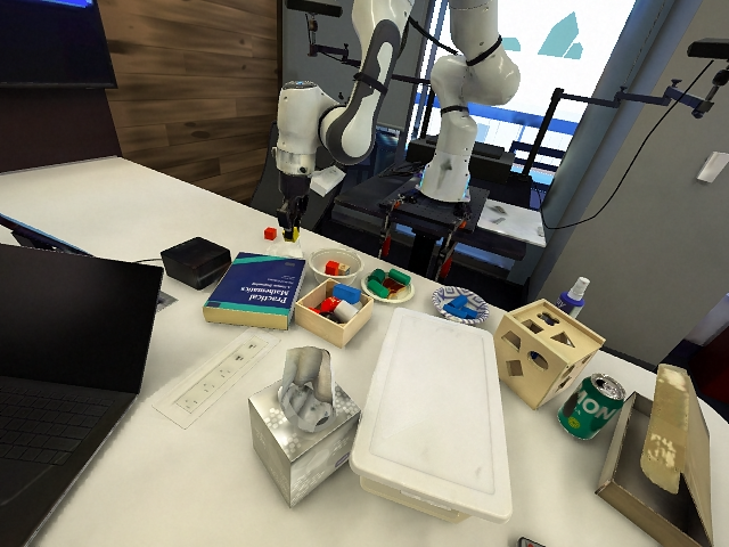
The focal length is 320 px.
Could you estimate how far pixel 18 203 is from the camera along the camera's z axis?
1.029 metres

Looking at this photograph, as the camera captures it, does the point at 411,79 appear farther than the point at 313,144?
Yes

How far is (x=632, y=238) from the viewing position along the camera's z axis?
5.142 ft

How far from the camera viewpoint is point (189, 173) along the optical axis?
7.206ft

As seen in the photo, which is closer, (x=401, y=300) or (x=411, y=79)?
(x=401, y=300)

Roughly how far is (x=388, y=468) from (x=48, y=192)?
1443 millimetres

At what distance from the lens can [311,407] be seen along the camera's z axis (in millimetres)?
456

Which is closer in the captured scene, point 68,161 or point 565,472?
point 565,472

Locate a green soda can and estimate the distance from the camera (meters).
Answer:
(590, 409), 0.557 meters

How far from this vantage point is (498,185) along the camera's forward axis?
1430mm

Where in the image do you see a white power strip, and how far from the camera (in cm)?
(197, 391), 57.4 cm

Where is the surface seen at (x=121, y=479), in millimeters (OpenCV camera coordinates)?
(-341, 288, 450)

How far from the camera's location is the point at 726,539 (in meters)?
0.492

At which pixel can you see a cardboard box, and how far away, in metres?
[660, 450], 0.463 metres

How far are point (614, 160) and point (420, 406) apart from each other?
1.616 m

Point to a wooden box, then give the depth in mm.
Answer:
(342, 333), 678 mm

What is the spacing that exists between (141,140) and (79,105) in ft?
1.851

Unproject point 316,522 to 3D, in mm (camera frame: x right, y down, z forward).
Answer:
(-66, 340, 439)

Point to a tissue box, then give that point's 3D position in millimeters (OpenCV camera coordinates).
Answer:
(312, 443), at (-64, 210, 396)

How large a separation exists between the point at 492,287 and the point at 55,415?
2.394 metres

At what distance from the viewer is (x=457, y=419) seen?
463 mm

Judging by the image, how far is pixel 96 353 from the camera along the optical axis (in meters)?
0.543
